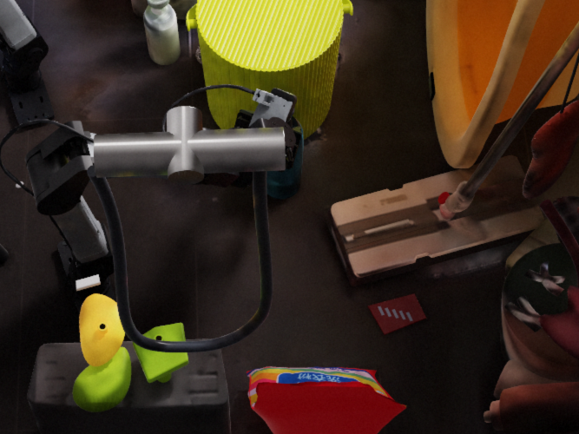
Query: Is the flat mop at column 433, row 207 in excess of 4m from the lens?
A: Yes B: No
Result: B
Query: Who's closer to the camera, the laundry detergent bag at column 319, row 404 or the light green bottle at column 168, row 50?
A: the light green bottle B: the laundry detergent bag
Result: B
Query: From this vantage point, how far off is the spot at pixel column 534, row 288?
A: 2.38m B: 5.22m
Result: A
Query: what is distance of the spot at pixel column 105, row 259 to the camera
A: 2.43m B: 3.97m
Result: A
